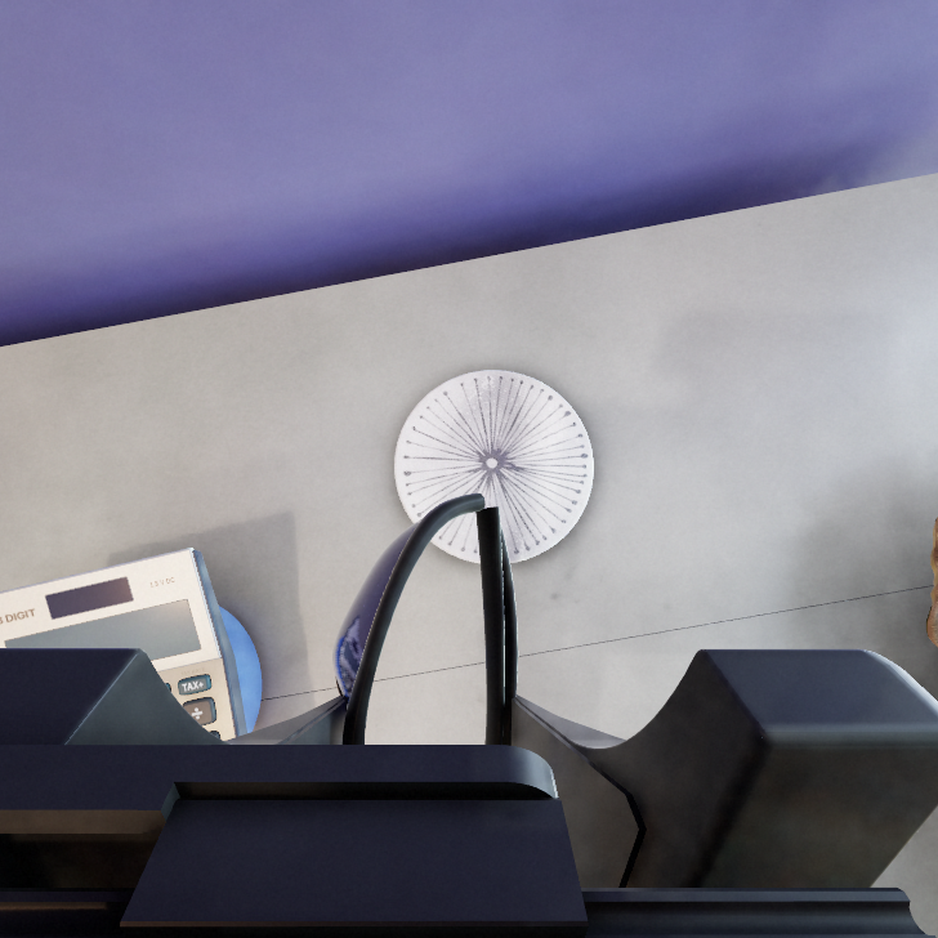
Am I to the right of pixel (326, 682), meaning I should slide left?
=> Yep
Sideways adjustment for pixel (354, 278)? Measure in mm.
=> My estimate is 51 mm left.
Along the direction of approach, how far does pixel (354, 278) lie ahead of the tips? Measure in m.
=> Roughly 0.254 m ahead of the tips.
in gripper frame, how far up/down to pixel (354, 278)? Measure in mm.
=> Go 104 mm up.
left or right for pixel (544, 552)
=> Pretty sure it's right.
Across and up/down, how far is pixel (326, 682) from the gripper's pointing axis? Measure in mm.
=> It's 53 mm left and 71 mm down.
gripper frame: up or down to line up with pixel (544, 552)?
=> Move down.
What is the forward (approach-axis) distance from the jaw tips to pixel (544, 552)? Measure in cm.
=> Still 10.6 cm.
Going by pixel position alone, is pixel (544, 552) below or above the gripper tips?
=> Pixel (544, 552) appears above the gripper tips in the picture.
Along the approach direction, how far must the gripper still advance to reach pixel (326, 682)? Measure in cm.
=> 7.1 cm from the fingertips.
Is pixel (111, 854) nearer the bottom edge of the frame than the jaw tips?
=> Yep.
